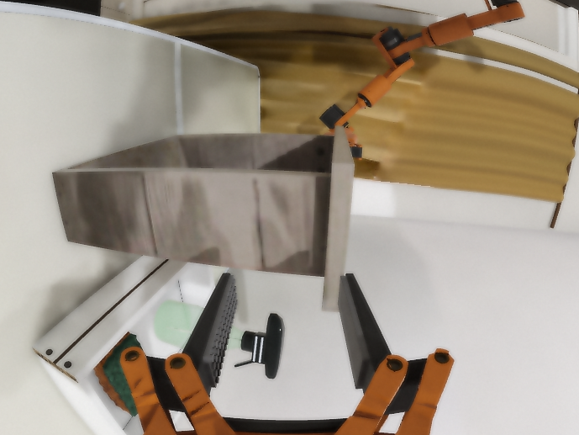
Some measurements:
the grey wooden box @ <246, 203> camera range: 21.8 cm
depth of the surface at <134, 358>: 9.0 cm
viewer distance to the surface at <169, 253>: 24.9 cm
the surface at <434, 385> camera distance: 7.9 cm
